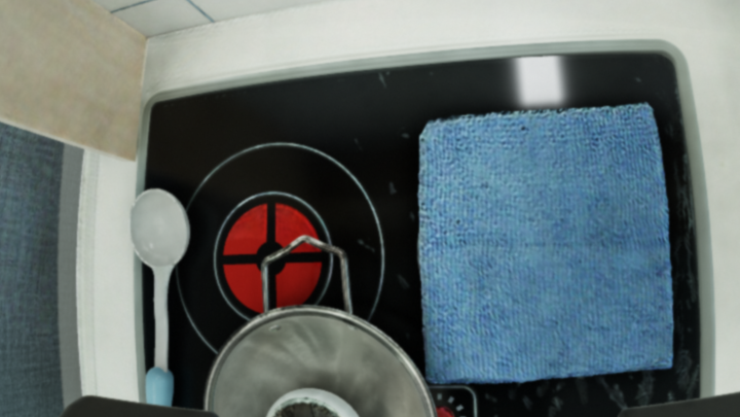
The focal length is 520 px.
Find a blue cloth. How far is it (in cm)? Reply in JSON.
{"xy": [541, 247], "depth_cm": 20.4}
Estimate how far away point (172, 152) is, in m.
0.245
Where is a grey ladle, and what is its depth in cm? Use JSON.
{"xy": [163, 231], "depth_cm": 23.8}
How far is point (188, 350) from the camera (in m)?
0.230
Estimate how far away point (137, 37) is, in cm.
25.2
